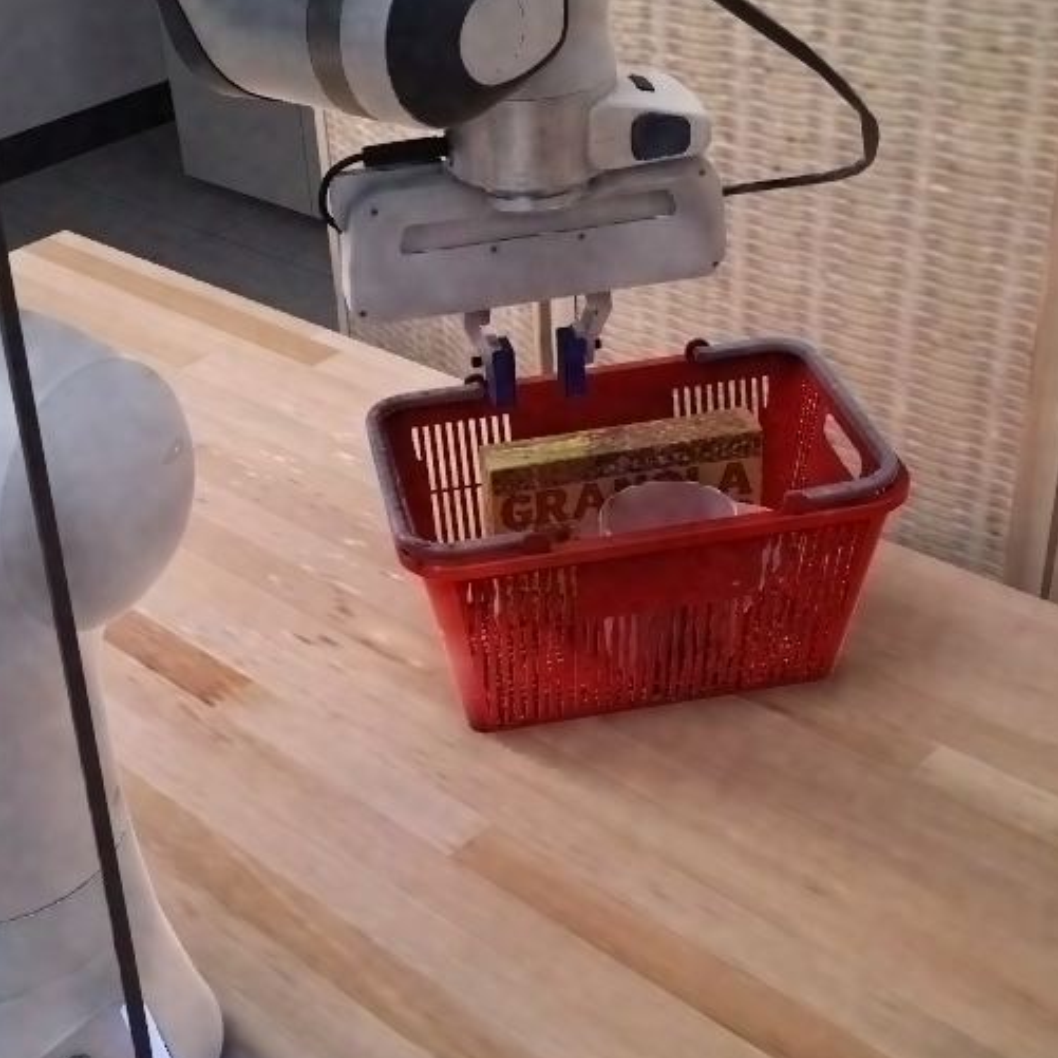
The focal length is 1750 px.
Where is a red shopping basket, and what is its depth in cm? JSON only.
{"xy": [619, 400], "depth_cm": 107.6}
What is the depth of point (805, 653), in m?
1.00
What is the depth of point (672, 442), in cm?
102.0
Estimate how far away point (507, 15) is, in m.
0.75
